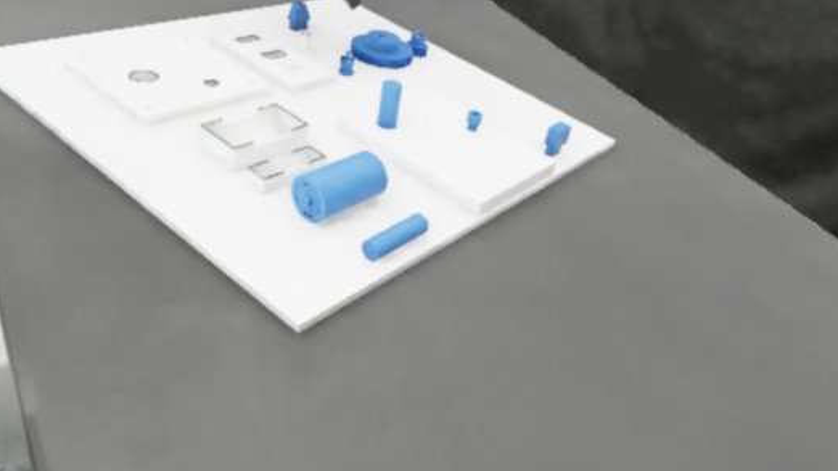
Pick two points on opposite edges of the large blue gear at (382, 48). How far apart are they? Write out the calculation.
Physical size ≈ 6.1 cm
Edge pixels: (350, 44), (413, 53)
Size in the image = sqrt((413 - 350)^2 + (53 - 44)^2) = 64 px
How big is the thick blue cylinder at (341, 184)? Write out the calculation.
Physical size ≈ 6.6 cm
Edge pixels: (294, 205), (384, 167)
Size in the image = sqrt((384 - 294)^2 + (205 - 167)^2) = 98 px
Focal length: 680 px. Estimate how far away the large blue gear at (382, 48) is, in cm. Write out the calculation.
Depth = focal length * physical size / size in the image = 680 * 6.1 / 64 = 64.8 cm
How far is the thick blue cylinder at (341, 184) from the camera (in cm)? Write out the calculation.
Depth = focal length * physical size / size in the image = 680 * 6.6 / 98 = 45.8 cm
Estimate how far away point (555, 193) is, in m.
0.568
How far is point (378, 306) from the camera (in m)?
0.415
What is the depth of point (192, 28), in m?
0.646
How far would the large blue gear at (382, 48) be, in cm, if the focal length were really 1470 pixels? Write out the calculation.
Depth = focal length * physical size / size in the image = 1470 * 6.1 / 64 = 140.1 cm
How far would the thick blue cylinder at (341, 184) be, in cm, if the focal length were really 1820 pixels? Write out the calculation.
Depth = focal length * physical size / size in the image = 1820 * 6.6 / 98 = 122.6 cm
